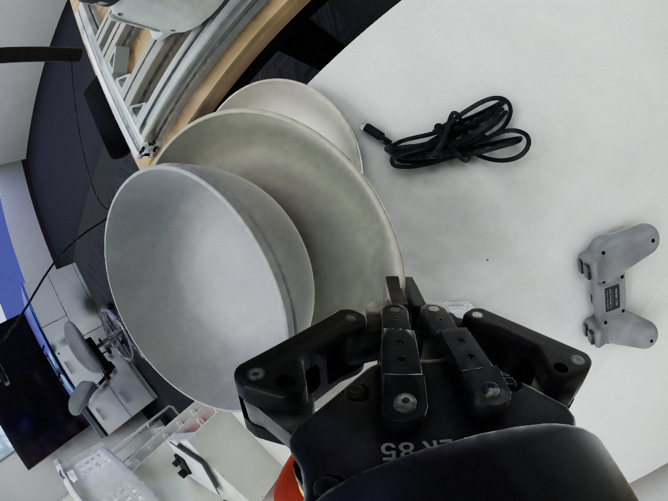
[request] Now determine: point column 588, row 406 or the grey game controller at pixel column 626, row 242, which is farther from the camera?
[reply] Point column 588, row 406
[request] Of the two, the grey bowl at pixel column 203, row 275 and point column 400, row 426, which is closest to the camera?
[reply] Point column 400, row 426
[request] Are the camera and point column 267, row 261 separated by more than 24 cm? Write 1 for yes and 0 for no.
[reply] 0
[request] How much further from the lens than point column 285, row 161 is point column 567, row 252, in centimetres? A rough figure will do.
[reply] Approx. 6 cm
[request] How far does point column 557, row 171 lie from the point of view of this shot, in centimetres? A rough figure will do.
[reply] Approx. 25 cm
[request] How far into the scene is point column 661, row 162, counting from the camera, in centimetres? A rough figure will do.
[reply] Approx. 18 cm
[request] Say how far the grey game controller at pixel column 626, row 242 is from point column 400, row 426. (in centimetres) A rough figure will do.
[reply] Approx. 30 cm
